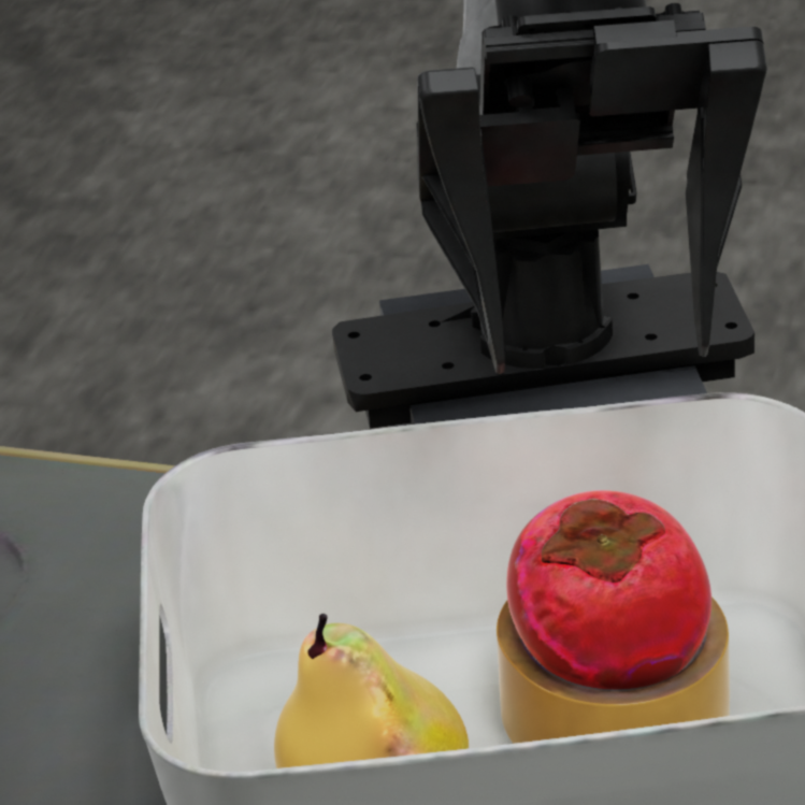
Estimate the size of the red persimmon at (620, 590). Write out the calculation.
Actual span: about 8.0 cm
Opposite edges: (506, 590), (711, 590)
Apparent span = 711 - 506 = 205 px
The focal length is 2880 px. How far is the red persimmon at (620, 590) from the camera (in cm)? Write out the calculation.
Depth = focal length * actual span / apparent span = 2880 * 8.0 / 205 = 112.4 cm
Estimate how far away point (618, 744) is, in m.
1.018
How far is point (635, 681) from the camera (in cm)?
111.0
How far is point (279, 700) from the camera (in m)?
1.185
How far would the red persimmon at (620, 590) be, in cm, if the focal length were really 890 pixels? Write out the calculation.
Depth = focal length * actual span / apparent span = 890 * 8.0 / 205 = 34.7 cm
